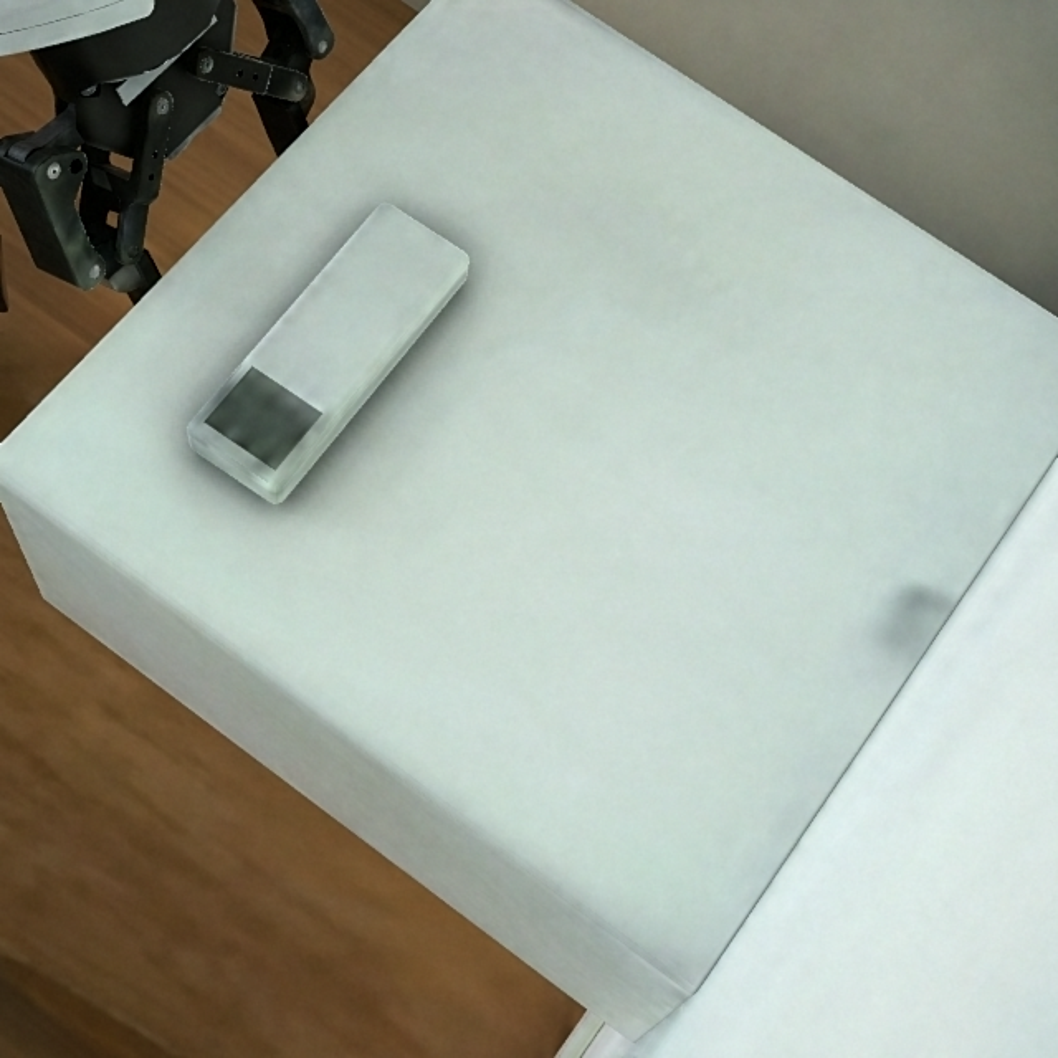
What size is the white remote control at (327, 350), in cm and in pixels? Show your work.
Physical size ~ 12.2 cm
Edge pixels: (227, 472), (429, 229)
Size in pixels = sqrt((429 - 227)**2 + (472 - 229)**2) = 316 px
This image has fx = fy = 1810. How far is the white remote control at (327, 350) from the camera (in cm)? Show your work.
Distance from the camera = focal length * physical size / size in pixels = 1810 * 12.2 / 316 = 69.9 cm
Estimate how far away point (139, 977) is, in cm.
119.8
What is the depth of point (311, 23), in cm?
71.9
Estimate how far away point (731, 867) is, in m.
0.616
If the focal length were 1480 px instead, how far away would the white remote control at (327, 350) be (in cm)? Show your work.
Distance from the camera = focal length * physical size / size in pixels = 1480 * 12.2 / 316 = 57.1 cm
